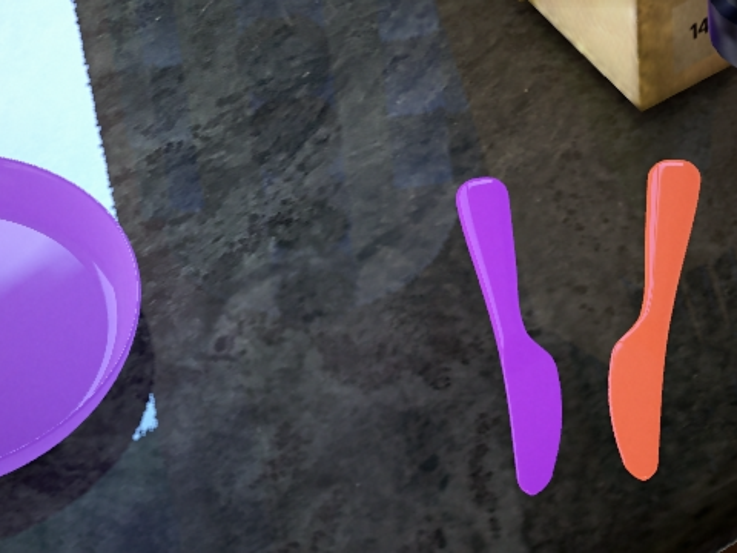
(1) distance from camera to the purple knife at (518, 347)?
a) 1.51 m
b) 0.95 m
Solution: a
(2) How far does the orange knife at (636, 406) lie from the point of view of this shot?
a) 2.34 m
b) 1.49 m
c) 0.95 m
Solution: b
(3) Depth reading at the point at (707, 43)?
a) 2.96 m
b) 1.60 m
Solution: b
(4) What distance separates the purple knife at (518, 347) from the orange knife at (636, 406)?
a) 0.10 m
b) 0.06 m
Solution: b
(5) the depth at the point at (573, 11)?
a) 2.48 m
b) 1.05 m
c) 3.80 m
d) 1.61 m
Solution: d
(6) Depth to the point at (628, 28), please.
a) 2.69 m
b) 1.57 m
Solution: b
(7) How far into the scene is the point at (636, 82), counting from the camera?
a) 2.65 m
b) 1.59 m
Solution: b
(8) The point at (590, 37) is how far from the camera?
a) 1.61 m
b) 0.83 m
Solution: a
